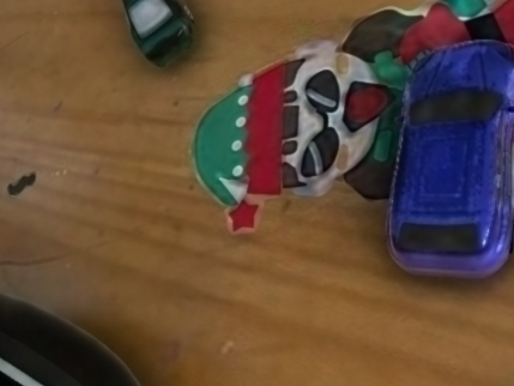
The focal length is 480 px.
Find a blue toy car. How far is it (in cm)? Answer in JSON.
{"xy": [465, 88], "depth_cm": 12.8}
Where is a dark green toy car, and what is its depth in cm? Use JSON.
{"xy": [144, 1], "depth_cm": 20.7}
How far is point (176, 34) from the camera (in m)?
0.204
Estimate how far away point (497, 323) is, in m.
0.127
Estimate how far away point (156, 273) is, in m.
0.186
